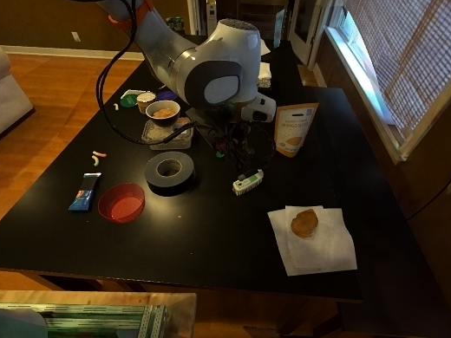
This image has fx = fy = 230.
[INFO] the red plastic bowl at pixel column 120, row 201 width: 128 millimeters
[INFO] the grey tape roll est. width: 153 millimeters
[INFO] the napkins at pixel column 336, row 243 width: 202 millimeters
